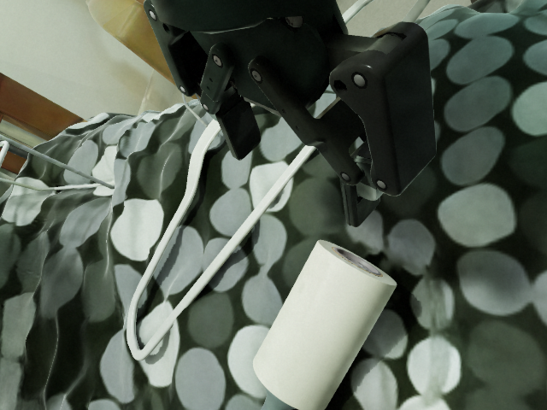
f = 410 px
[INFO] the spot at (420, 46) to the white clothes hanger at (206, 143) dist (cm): 34.0
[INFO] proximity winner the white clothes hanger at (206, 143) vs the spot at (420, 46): spot at (420, 46)
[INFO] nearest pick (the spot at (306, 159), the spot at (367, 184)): spot at (367, 184)
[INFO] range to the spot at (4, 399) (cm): 55.0
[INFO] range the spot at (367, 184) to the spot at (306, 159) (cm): 18.9
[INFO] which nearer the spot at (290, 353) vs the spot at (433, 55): spot at (290, 353)
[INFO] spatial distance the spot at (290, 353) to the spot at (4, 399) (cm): 49.3
